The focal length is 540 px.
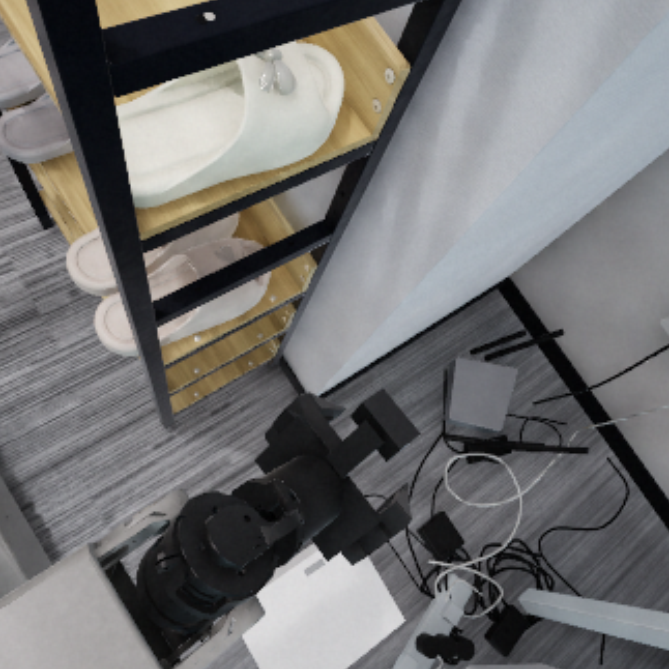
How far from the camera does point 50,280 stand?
1.263 metres

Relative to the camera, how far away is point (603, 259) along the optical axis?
123.3 centimetres

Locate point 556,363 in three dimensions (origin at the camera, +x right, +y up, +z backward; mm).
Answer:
(622, -83, -1503)

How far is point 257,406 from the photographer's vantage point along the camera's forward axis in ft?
4.200

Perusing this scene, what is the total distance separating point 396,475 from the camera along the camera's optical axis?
1306mm

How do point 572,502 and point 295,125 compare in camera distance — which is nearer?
point 295,125

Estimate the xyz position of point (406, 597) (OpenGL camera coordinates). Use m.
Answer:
(0.166, -0.605, -1.216)

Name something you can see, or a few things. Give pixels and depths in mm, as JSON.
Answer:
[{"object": "router", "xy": [491, 390], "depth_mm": 1397}]

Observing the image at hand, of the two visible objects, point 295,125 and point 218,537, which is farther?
point 295,125

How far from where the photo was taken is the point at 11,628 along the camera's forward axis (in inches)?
10.29

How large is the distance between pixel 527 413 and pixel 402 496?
1110 millimetres

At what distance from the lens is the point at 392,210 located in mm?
631

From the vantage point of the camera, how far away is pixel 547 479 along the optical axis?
140.0 centimetres

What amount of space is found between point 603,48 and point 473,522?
117.2 centimetres

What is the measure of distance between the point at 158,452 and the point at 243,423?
19.7cm

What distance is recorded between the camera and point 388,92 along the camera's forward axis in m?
0.481

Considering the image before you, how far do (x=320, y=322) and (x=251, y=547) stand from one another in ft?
2.257

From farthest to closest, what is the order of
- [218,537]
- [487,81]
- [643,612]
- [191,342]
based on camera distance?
[643,612] > [191,342] > [487,81] > [218,537]
